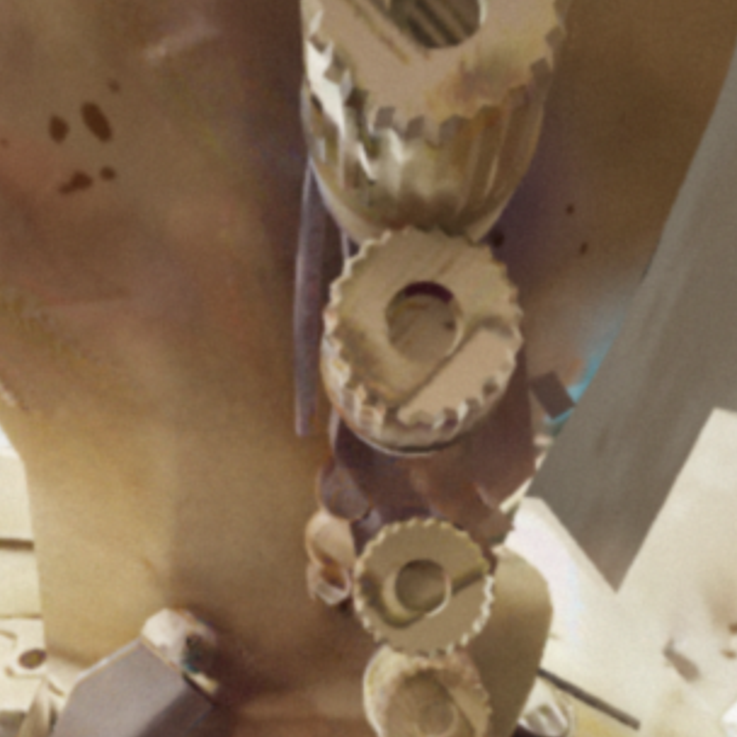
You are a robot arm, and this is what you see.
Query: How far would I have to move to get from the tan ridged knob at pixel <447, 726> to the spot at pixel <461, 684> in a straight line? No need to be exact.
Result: 1 cm
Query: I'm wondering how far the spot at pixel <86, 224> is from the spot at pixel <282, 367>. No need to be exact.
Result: 4 cm
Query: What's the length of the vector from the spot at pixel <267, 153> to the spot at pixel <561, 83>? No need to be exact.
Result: 5 cm
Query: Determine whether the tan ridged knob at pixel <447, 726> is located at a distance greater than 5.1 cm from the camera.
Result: yes
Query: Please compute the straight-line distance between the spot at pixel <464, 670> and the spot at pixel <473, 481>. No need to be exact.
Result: 4 cm
